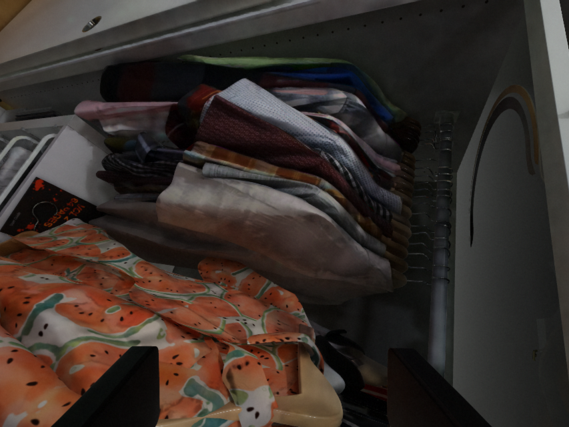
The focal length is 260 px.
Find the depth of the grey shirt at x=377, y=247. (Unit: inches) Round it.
Roughly 20 in
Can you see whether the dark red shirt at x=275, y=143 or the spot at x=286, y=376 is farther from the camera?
The dark red shirt at x=275, y=143
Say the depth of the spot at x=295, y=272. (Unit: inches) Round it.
Roughly 24 in
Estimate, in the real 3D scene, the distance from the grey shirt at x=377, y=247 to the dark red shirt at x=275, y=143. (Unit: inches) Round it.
Roughly 11 in
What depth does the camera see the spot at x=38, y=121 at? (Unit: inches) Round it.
Roughly 30 in
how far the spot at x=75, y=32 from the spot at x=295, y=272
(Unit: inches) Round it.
Roughly 35 in
